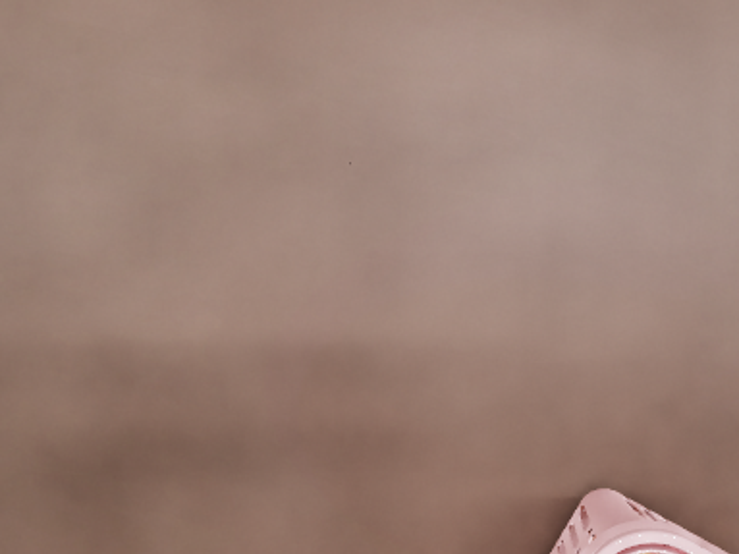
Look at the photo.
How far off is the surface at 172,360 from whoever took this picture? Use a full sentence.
The surface at 172,360 has a depth from the camera of 25.3 in.
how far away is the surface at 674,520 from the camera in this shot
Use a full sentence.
The estimated depth of the surface at 674,520 from the camera is 24.0 in.
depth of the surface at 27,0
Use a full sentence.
The range from the camera to the surface at 27,0 is 25.1 in.
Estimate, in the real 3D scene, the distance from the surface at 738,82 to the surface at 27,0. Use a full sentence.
Going straight from the surface at 738,82 to the surface at 27,0 covers 22.9 in.
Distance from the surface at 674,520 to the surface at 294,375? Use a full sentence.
The segment joining the surface at 294,375 and the surface at 674,520 has a length of 13.7 in.
